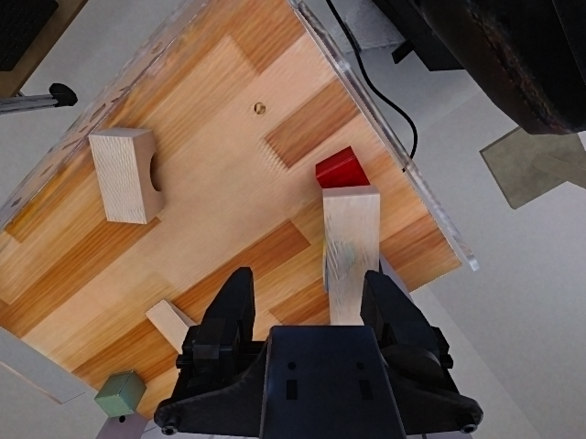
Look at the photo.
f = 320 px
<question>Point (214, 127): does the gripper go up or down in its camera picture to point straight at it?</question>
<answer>up</answer>
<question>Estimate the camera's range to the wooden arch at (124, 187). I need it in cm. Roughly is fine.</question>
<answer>21</answer>
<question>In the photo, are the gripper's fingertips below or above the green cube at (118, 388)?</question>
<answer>above</answer>
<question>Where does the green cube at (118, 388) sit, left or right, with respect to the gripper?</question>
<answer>left</answer>
